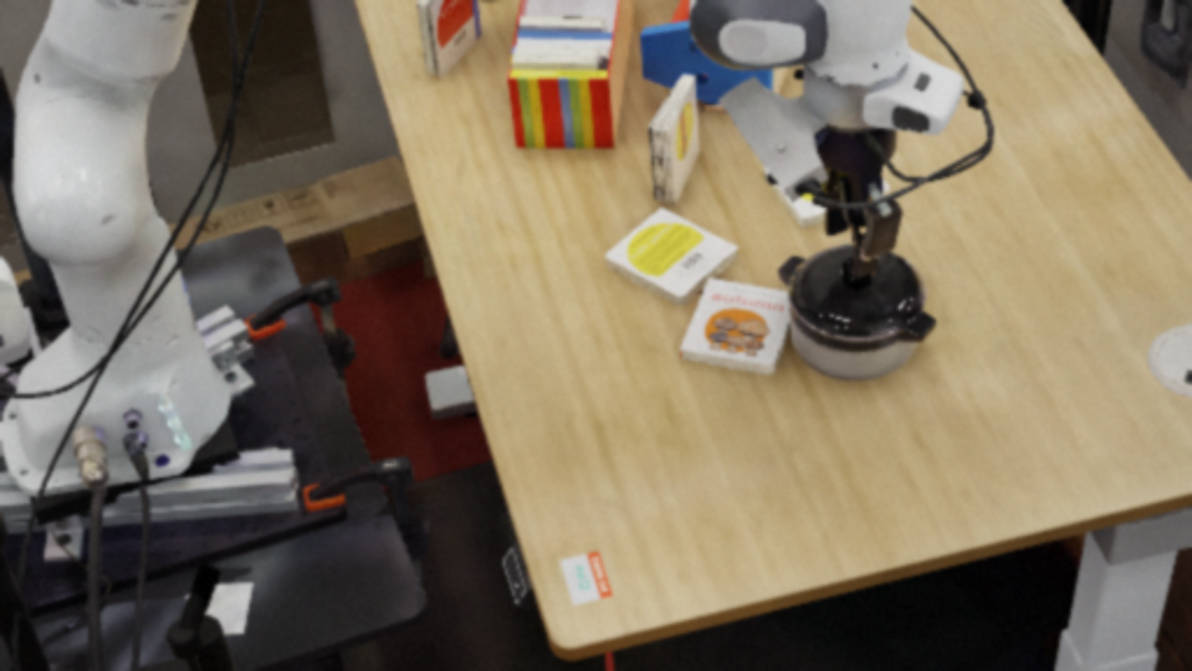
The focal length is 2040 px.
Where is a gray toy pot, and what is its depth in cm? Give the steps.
Location: (825, 357)
Edges: (794, 344), (917, 346)
Span in the image = sqrt((917 - 794)^2 + (346 - 344)^2) = 123 px
True span ≈ 11.3 cm
Depth = focal length * true span / span in the image = 2040 * 11.3 / 123 = 187.4 cm
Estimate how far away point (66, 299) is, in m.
1.859
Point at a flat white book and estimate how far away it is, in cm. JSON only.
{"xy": [653, 255], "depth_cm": 201.1}
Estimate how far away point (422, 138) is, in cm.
218.3
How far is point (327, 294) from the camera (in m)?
2.177
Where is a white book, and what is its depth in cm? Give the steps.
Location: (673, 112)
Edges: (673, 86), (673, 204)
Span in the image = 204 - 86 = 118 px
True span ≈ 11.9 cm
Depth = focal length * true span / span in the image = 2040 * 11.9 / 118 = 205.7 cm
